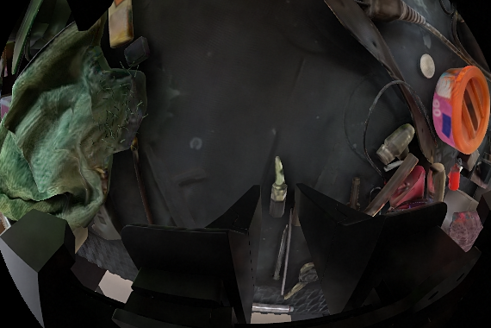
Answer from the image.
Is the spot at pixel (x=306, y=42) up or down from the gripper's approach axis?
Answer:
up
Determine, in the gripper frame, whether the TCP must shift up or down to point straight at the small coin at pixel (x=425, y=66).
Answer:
up
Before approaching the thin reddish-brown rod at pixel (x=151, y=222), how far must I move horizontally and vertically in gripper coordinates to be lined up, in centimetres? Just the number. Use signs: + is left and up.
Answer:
(+9.7, -3.5)
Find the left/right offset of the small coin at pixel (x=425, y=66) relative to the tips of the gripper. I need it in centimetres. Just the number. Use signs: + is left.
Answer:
-11.4
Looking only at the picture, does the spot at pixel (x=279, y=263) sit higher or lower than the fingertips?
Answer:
Lower.
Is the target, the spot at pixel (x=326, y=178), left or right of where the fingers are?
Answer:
right
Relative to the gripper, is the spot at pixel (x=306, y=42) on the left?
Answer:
No.
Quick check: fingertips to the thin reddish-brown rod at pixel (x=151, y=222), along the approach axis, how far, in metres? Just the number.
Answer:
0.011
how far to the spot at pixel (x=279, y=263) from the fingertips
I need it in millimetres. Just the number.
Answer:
81
